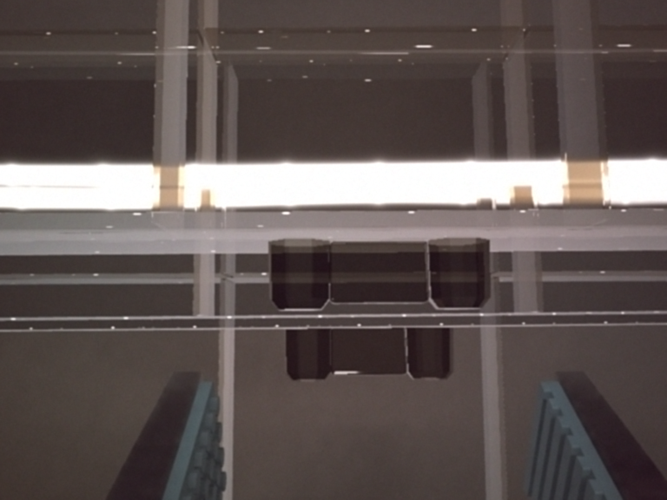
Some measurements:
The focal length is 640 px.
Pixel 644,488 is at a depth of eight centimetres.
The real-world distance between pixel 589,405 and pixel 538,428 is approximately one centimetre.
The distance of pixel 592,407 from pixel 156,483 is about six centimetres.
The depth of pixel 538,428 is ten centimetres.
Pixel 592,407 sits ten centimetres from the camera.
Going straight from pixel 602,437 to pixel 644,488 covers one centimetre.
